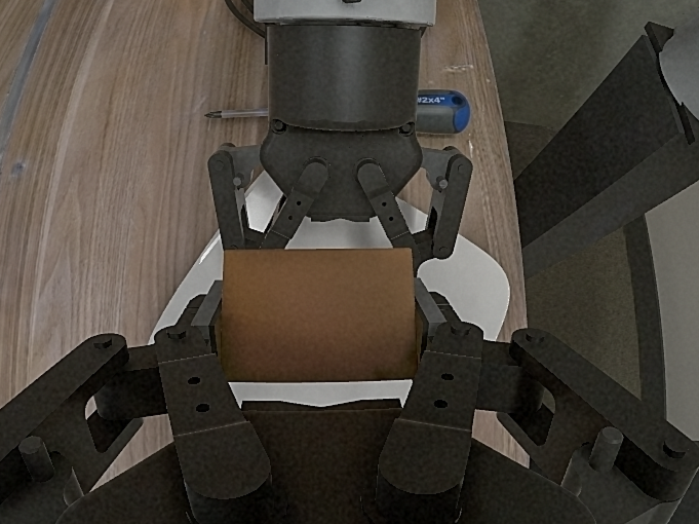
Query: I'd like to know how much farther the spot at 581,206 is than the spot at 499,324 from where the camera is.
A. 31.9 cm
B. 56.4 cm
Result: A
Query: What's the camera depth reading for the orange brown block at 373,333?
A. 12.6 cm
B. 6.9 cm
Result: A
Query: Work out whether the spot at 90,209 or the spot at 53,6 is the more distant one.
A. the spot at 90,209
B. the spot at 53,6
Result: B
Query: Measure the straight-line distance from the spot at 547,217 to the spot at 397,290.
A. 106.4 cm
B. 70.0 cm
C. 46.1 cm
D. 161.7 cm
Result: B
